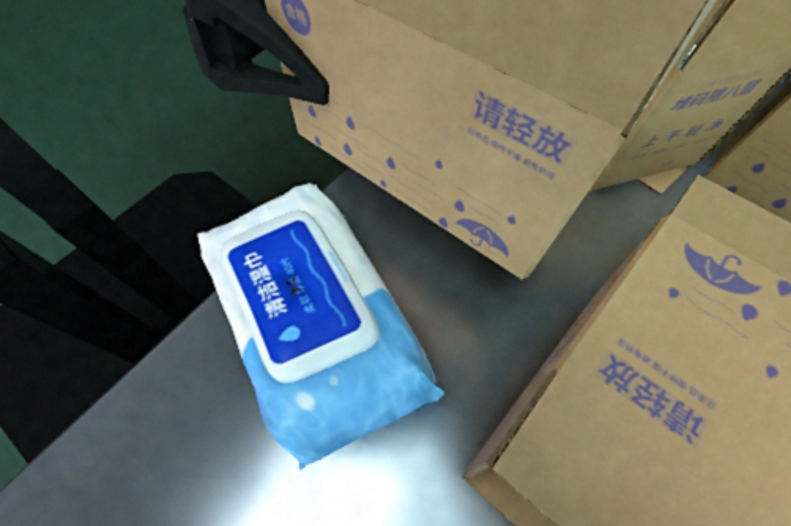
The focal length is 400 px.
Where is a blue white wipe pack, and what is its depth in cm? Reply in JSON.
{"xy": [325, 339], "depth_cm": 20.8}
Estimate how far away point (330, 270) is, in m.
0.231
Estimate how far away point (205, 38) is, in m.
0.213
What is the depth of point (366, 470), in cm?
22.6
